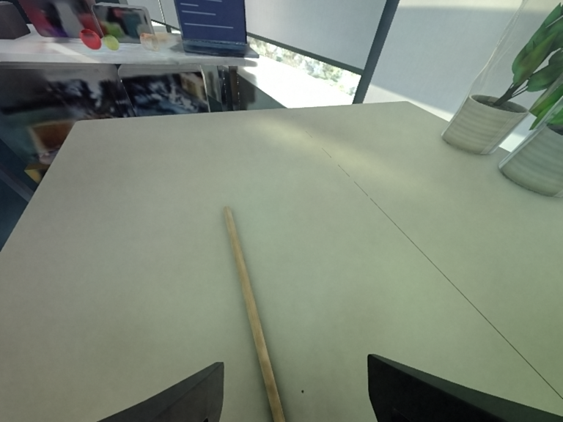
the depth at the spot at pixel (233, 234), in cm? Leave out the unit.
20.9
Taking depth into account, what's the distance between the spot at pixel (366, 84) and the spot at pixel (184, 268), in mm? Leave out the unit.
1104
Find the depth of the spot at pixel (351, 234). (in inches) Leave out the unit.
9.2
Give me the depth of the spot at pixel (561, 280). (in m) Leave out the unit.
0.216
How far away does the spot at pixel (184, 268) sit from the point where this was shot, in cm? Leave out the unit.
18.8
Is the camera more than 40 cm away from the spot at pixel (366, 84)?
Yes
